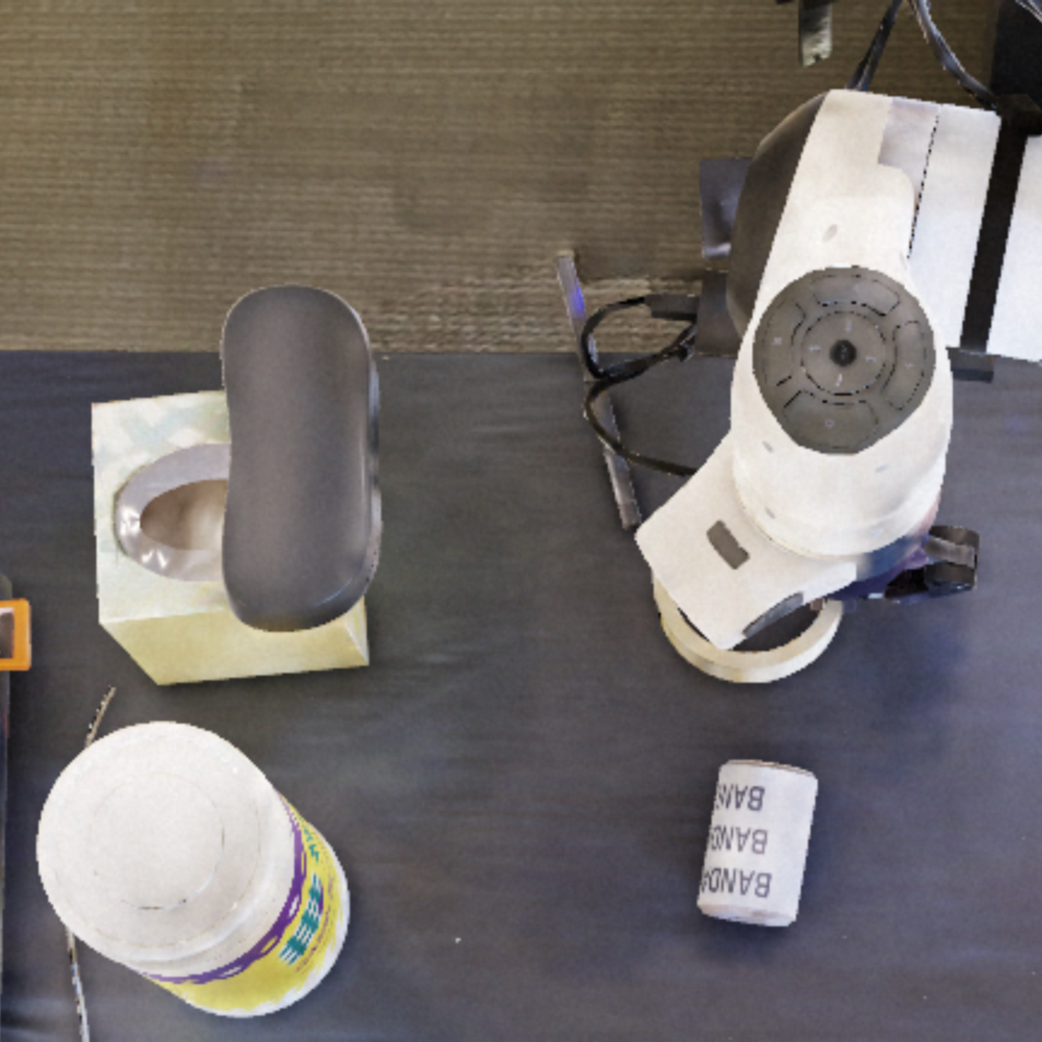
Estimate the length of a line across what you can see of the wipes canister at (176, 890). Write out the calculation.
Real span ≈ 10.1 cm
Endpoints: (109, 957), (276, 791)
Apparent span = √((276 − 109)² + (957 − 791)²) = 235 px
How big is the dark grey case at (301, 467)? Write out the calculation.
Real span ≈ 16.4 cm
Endpoints: (301, 284), (301, 629)
Apparent span = 629 − 284 = 345 px
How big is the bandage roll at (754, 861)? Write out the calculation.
Real span ≈ 7.7 cm
Endpoints: (744, 921), (771, 762)
Apparent span = √((771 − 744)² + (921 − 762)²) = 161 px
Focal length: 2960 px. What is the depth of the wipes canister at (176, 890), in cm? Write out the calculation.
Distance from the camera = focal length × real span / apparent span = 2960 × 10.1 / 235 = 127.2 cm
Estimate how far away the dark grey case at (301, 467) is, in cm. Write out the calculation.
Distance from the camera = focal length × real span / apparent span = 2960 × 16.4 / 345 = 140.7 cm
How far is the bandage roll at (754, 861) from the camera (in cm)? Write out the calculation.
Distance from the camera = focal length × real span / apparent span = 2960 × 7.7 / 161 = 141.6 cm
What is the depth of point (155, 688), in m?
1.522
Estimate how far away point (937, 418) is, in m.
1.131
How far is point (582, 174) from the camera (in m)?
2.345
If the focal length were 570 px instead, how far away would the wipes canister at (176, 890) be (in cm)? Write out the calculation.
Distance from the camera = focal length × real span / apparent span = 570 × 10.1 / 235 = 24.5 cm
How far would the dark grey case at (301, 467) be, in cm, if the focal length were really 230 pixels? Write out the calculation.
Distance from the camera = focal length × real span / apparent span = 230 × 16.4 / 345 = 10.9 cm
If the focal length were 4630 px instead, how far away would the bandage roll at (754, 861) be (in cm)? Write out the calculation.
Distance from the camera = focal length × real span / apparent span = 4630 × 7.7 / 161 = 221.4 cm
